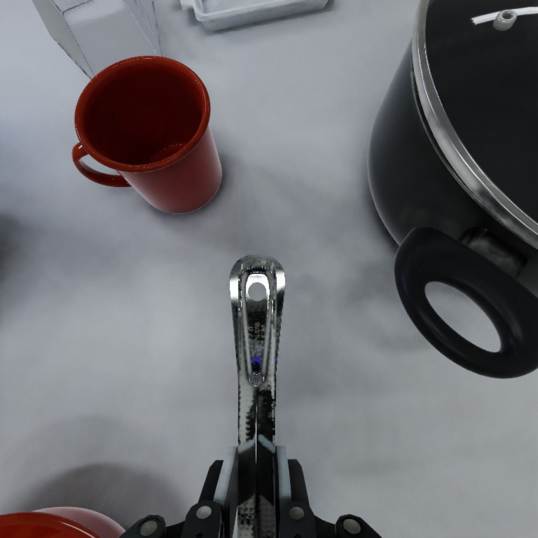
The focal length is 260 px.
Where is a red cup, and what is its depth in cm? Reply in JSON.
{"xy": [154, 130], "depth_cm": 24.0}
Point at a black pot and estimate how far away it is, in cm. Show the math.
Pixel: (430, 206)
Opposite edges: (375, 117), (527, 374)
Size in pixels = √((527 - 375)² + (374 - 117)²) = 299 px
Physical size ≈ 18.4 cm
Depth = focal length · physical size / size in pixels = 260 · 18.4 / 299 = 16.0 cm
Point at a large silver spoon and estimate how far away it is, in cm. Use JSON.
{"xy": [254, 334], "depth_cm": 13.3}
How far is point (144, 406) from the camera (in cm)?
21.2
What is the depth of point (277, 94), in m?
0.278
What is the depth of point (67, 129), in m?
0.270
